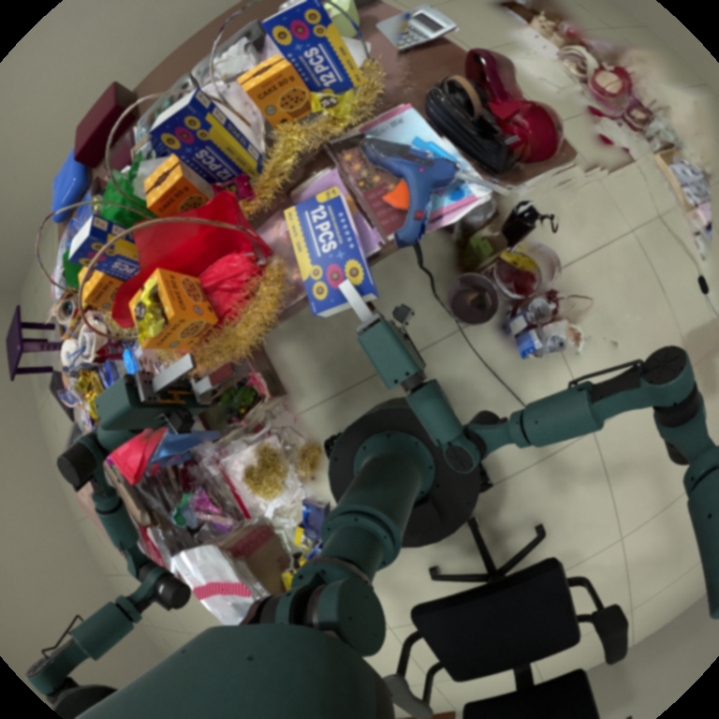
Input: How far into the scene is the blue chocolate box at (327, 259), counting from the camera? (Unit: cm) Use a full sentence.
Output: The blue chocolate box at (327, 259) lies at roughly 44.9 cm from the camera.
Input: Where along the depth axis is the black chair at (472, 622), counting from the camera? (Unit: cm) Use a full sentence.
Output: The distance from the camera to the black chair at (472, 622) is 68.8 cm.
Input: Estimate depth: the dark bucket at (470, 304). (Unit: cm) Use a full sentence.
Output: The z-distance from the camera to the dark bucket at (470, 304) is 112.1 cm.
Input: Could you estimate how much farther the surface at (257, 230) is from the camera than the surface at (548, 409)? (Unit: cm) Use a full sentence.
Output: The depth gap between the surface at (548, 409) and the farther surface at (257, 230) is 20.5 cm.
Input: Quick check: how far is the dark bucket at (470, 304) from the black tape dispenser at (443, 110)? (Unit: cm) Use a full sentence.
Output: The segment joining the dark bucket at (470, 304) and the black tape dispenser at (443, 110) has a length of 80.0 cm.
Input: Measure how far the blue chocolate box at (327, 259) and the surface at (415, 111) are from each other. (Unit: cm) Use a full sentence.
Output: The Euclidean distance from the blue chocolate box at (327, 259) to the surface at (415, 111) measures 33.0 cm.
